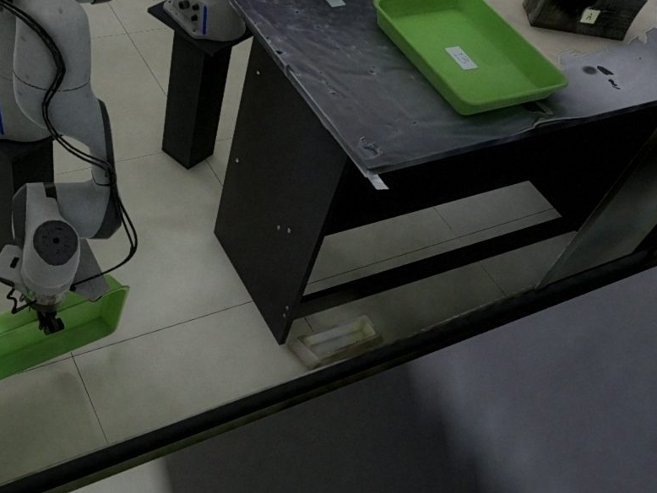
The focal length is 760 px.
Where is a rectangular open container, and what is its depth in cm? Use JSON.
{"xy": [311, 349], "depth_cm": 190.2}
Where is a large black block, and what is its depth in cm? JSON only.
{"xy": [594, 10], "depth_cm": 167.8}
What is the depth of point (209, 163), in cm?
232.2
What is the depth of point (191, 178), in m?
2.27
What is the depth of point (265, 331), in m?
1.96
